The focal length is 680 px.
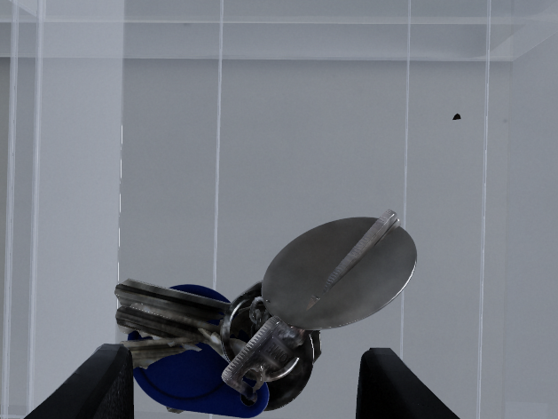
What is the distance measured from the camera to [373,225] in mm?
174

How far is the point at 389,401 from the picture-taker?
0.334 feet

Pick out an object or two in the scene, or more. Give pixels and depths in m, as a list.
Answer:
- keys (202, 343): 0.174 m

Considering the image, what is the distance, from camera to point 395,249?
0.576 ft

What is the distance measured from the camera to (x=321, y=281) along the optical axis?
0.171 m

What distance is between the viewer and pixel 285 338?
0.169 metres

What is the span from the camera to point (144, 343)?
173 millimetres

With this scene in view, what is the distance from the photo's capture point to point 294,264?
0.565 ft
